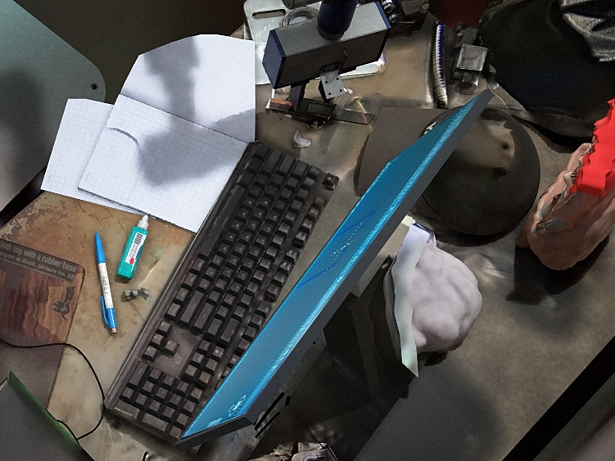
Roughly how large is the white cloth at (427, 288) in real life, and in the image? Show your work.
Physical size ≈ 13.2 cm
Opposite edges: (388, 327), (459, 259)
Apparent size = √((459 − 388)² + (327 − 259)²) = 98 px
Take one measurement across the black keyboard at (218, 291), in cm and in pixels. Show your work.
Physical size ≈ 13.8 cm
Opposite edges: (177, 268), (266, 318)
Apparent size = √((266 − 177)² + (318 − 268)²) = 102 px
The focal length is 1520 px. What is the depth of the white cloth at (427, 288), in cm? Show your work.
Distance from the camera = focal length × physical size ÷ apparent size = 1520 × 13.2 ÷ 98 = 204.7 cm
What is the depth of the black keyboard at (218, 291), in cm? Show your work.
Distance from the camera = focal length × physical size ÷ apparent size = 1520 × 13.8 ÷ 102 = 205.6 cm
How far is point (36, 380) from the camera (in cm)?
196.9
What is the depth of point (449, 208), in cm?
206.8
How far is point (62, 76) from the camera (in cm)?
259.9
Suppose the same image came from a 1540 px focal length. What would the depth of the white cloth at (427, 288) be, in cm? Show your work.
Distance from the camera = focal length × physical size ÷ apparent size = 1540 × 13.2 ÷ 98 = 207.4 cm
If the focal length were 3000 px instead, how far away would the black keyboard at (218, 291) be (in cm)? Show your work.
Distance from the camera = focal length × physical size ÷ apparent size = 3000 × 13.8 ÷ 102 = 405.9 cm
